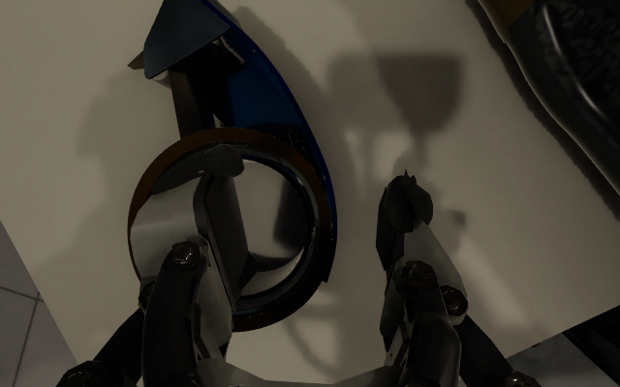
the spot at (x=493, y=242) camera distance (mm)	196
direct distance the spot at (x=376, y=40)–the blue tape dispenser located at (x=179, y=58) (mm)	114
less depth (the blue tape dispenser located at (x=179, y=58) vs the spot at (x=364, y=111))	blue tape dispenser located at (x=179, y=58)
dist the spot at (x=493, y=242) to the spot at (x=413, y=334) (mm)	155
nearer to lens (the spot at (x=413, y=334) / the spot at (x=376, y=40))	spot at (x=413, y=334)
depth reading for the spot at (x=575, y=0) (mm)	140
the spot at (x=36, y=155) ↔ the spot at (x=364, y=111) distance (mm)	205
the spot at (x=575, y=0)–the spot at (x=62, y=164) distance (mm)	283
